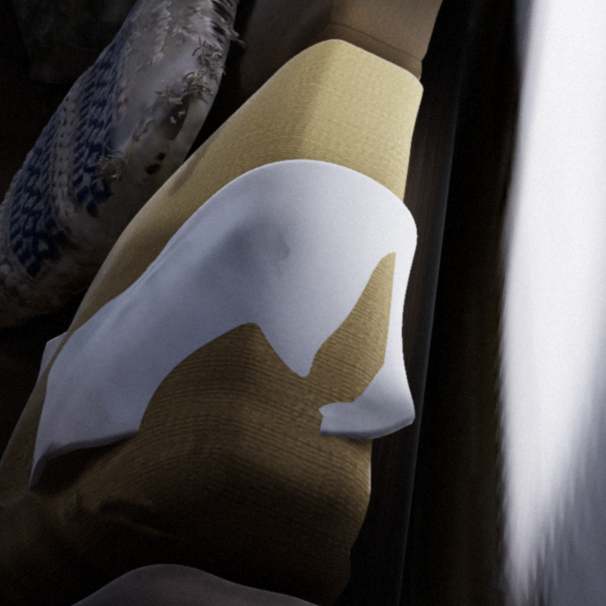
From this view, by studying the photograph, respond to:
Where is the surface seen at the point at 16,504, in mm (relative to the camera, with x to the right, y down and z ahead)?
(-198, 140, 581)

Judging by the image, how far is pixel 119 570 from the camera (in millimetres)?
491

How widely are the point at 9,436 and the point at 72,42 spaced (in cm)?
79.1

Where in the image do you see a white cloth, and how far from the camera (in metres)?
(246, 243), 0.553 metres

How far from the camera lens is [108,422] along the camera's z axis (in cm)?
51.7

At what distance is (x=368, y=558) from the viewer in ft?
1.693

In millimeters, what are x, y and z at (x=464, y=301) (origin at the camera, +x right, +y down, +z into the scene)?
(218, -2, 1138)

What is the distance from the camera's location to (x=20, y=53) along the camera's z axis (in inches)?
61.19

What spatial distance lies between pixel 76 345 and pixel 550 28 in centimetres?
51.9

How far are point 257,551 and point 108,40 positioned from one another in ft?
3.748

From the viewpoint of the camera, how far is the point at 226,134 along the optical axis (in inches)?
28.35

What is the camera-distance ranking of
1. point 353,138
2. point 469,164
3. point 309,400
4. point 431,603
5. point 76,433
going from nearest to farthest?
point 309,400 < point 76,433 < point 353,138 < point 431,603 < point 469,164

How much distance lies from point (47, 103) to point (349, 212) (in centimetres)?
101.6

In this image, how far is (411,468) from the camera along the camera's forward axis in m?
0.594

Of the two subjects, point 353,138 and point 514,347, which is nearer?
point 353,138

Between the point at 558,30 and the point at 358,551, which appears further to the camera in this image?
the point at 558,30

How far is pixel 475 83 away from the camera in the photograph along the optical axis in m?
1.433

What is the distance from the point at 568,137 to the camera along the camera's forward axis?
0.644 m
